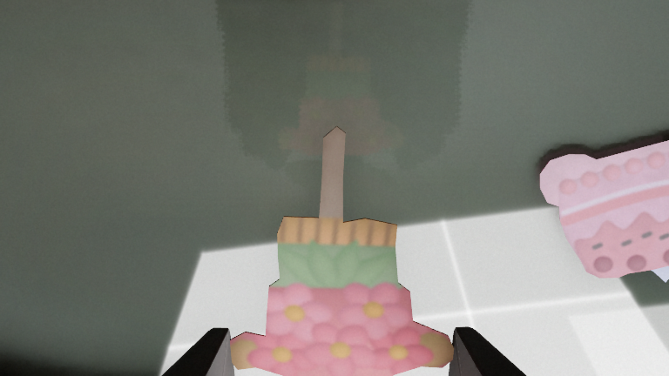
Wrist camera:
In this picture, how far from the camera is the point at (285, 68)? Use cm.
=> 12.2 cm
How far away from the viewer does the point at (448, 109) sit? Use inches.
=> 4.9 in
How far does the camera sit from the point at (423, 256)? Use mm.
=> 143 mm
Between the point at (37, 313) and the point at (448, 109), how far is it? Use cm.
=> 11.2 cm
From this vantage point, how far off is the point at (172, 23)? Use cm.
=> 11.8 cm
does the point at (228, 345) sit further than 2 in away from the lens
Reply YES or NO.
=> YES
